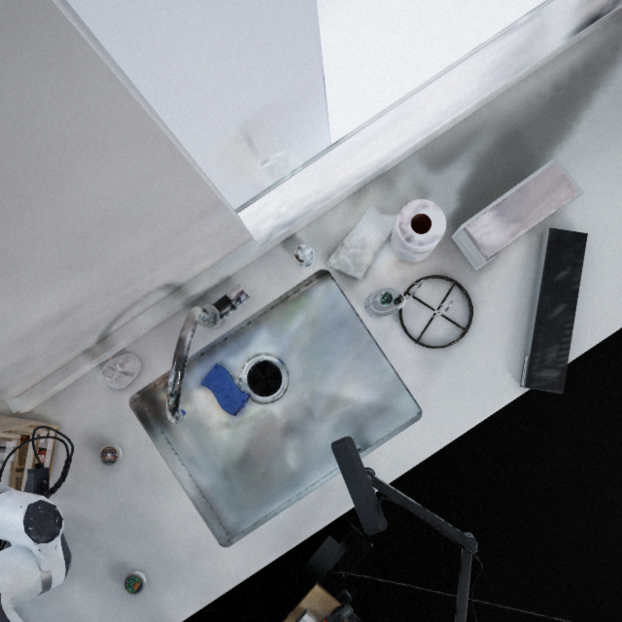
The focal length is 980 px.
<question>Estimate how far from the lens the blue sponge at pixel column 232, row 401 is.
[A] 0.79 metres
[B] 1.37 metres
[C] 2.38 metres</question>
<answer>[C]</answer>
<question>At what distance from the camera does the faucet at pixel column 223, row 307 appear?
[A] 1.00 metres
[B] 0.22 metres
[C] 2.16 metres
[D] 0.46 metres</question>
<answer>[C]</answer>
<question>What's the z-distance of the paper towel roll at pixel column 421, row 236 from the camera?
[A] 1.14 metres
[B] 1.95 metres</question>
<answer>[B]</answer>
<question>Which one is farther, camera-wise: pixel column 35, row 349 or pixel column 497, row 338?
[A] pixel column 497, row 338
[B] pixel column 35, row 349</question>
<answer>[A]</answer>
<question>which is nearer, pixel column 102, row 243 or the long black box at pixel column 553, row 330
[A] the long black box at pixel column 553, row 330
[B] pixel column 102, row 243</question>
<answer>[B]</answer>
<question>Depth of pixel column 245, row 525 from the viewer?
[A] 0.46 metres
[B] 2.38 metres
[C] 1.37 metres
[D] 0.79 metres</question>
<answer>[B]</answer>
